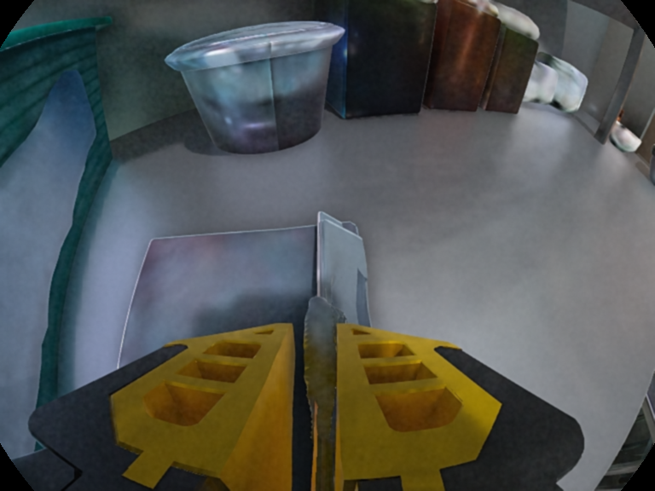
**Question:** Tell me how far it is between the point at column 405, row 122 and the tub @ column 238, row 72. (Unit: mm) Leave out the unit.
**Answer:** 168

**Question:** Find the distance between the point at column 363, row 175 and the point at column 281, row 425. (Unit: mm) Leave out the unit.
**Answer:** 158

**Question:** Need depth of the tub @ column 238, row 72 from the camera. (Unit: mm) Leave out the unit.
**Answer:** 131

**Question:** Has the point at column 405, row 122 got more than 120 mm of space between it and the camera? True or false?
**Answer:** true

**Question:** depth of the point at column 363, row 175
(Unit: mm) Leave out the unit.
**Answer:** 174

